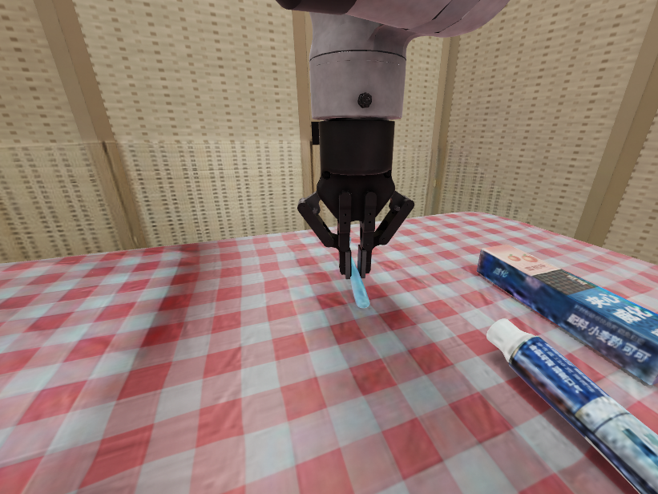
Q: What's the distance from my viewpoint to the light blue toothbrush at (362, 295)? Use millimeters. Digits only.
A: 282
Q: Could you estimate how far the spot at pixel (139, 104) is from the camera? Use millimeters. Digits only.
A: 671
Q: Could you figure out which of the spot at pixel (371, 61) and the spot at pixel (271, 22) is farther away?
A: spot at pixel (271, 22)
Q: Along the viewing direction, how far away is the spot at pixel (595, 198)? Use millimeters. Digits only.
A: 673
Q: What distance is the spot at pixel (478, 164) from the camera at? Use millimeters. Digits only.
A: 902
